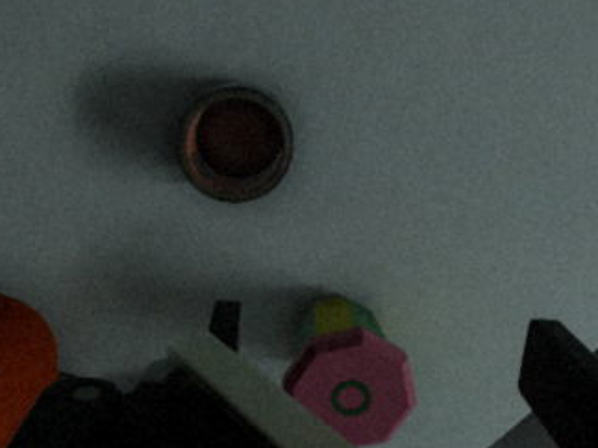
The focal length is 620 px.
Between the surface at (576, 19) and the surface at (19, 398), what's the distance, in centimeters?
26.9

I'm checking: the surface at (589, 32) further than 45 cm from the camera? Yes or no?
No

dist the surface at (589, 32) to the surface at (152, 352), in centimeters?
23.8

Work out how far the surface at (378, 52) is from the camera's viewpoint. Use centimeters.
25.6

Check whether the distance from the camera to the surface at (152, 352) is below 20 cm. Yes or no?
No

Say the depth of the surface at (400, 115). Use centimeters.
26.4

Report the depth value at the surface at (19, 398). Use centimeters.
23.6

